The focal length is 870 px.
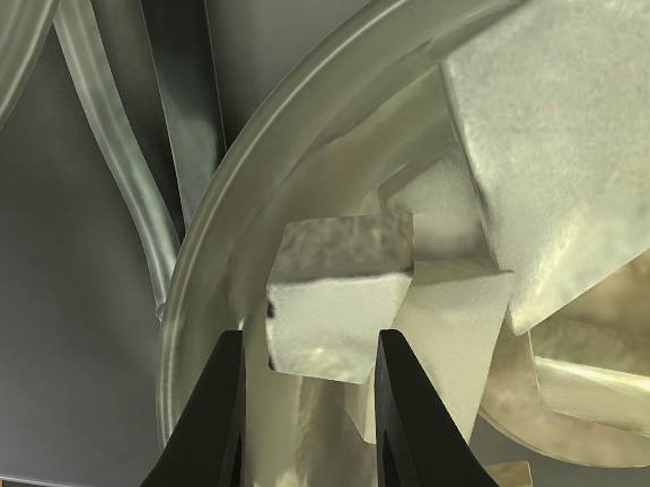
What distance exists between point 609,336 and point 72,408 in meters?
0.141

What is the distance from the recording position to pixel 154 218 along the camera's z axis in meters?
0.210

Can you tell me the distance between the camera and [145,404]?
0.238m

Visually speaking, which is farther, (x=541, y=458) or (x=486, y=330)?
(x=541, y=458)

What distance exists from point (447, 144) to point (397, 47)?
0.036 m

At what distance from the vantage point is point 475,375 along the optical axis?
0.184 metres

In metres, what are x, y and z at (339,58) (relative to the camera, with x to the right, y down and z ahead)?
(0.002, -0.029, 0.138)

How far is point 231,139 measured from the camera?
0.721 ft

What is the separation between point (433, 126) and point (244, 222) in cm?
7.1

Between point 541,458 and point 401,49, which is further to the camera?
point 541,458

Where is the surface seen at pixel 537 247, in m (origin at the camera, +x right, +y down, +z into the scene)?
(0.043, 0.001, 0.178)

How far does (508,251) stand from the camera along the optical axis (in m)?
0.177

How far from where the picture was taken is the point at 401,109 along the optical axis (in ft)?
0.620

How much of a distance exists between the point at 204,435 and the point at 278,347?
0.065 metres

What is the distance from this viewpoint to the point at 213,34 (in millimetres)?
213

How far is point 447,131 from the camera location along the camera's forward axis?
21.4cm

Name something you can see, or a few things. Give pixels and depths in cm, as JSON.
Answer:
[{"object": "tofu cube", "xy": [334, 329], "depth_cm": 17.1}]

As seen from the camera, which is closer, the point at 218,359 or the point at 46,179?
the point at 218,359
